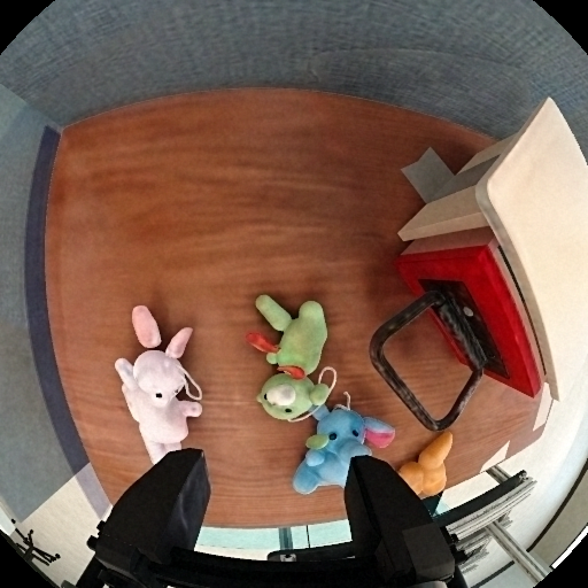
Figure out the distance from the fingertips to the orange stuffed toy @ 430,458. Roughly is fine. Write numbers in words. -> eighteen centimetres
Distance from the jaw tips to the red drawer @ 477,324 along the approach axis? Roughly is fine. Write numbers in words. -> five centimetres
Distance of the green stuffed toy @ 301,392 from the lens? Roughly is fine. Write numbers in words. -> fourteen centimetres
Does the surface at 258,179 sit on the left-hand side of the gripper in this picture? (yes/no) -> yes
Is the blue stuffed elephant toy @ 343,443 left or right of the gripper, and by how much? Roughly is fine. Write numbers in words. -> right: four centimetres
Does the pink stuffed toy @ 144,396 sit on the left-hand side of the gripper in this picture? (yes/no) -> yes
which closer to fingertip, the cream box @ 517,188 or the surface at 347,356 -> the surface at 347,356
